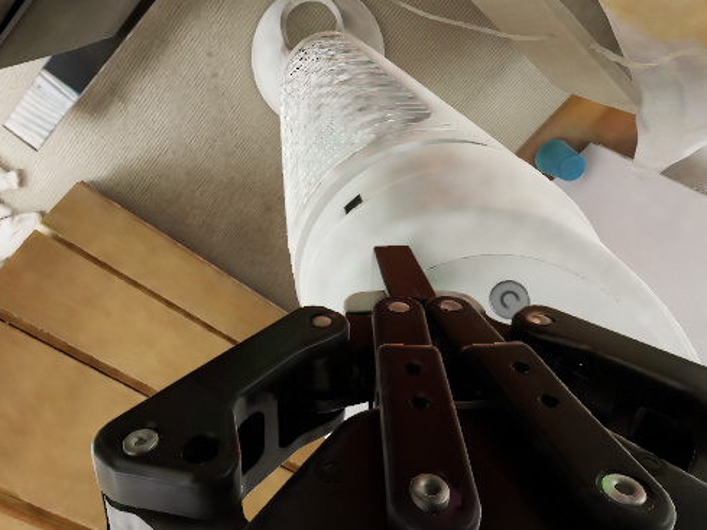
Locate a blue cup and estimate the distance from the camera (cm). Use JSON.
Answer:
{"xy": [555, 155], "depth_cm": 111.3}

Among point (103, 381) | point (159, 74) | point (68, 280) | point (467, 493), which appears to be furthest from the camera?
point (159, 74)

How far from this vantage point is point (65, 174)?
1.057 metres

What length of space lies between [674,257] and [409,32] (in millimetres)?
605

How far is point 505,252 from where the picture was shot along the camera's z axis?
0.558 ft

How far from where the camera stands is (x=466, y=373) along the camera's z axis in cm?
10.5

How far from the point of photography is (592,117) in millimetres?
1155

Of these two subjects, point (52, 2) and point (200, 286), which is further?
point (200, 286)

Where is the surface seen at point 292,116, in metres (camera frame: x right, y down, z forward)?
(-0.047, -0.115, 0.411)

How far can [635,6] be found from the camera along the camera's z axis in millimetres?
558

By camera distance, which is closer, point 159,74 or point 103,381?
point 103,381

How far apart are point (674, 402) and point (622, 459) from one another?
34mm

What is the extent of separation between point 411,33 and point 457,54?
0.329ft

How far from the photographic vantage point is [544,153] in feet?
3.743

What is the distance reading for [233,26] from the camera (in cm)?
98.5

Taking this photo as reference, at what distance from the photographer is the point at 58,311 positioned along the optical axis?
0.703 metres

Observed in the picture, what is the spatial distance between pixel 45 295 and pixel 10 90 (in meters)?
0.512

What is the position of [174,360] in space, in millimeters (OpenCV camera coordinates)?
(-271, 144, 795)
